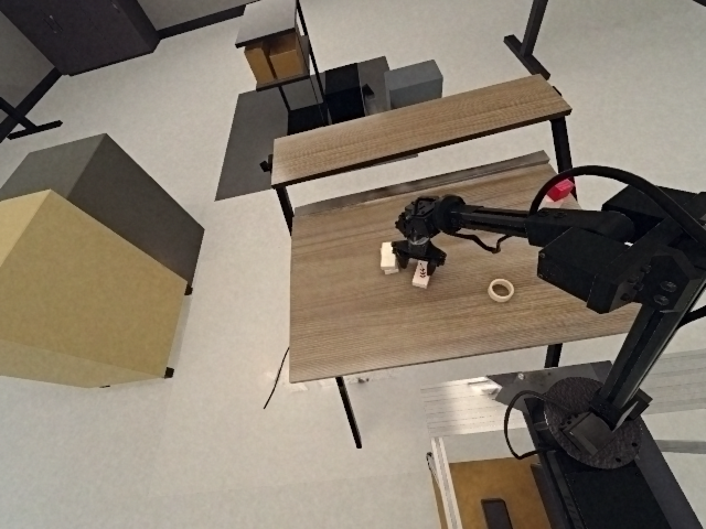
* **nearer to lens (pixel (430, 133) / pixel (666, 277)):** Pixel (666, 277)
* **depth of pixel (641, 345):** 233 millimetres
* **pixel (430, 133) → pixel (641, 345) length:** 518 millimetres
